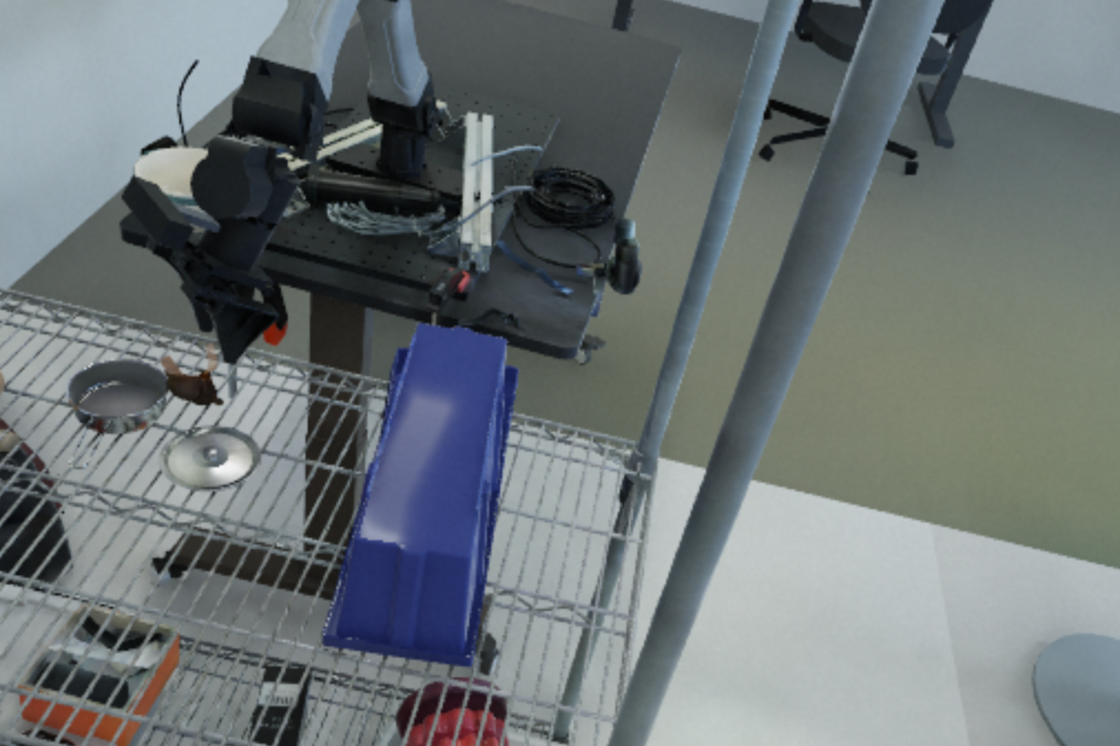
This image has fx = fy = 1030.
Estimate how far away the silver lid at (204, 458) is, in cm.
99.9
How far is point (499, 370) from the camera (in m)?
1.065
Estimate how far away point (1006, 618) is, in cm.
214.1
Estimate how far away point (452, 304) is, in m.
1.297
